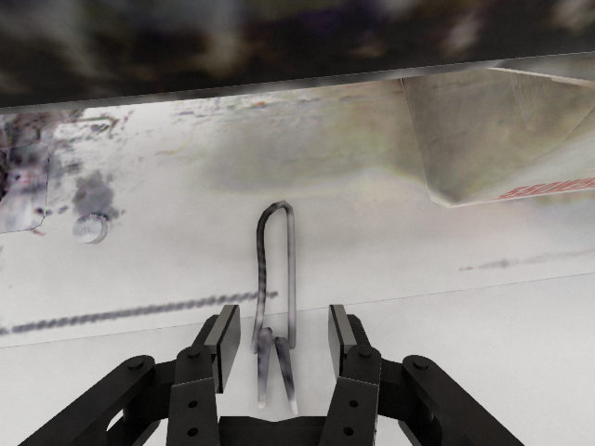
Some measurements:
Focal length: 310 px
1. How far off is the dark grey tapered rod at [281, 347] from whoever took this picture, in cm? Roughly is fine.
18 centimeters
2. How far off is point [278, 133] from whoever took this picture, in cm? Roughly is fine.
22 centimeters
3. How far off is point [279, 106] from whoever took this picture, in cm? Roughly is fine.
23 centimeters
4. How far off is point [463, 425] from whoever took this picture, in cm? Roughly is fine.
8 centimeters
5. How far off is point [185, 122] from whoever took this picture, in cm? Roughly is fine.
22 centimeters
6. How far off is point [466, 137] from whoever took this picture, in cm? Roughly is fine.
16 centimeters
7. How far away from the viewer does point [375, 288] sit, in cm? Roughly is fine.
20 centimeters
8. Compute the depth of point [581, 101] in camera coordinates. Measure in cm. Roughly is fine.
9 centimeters
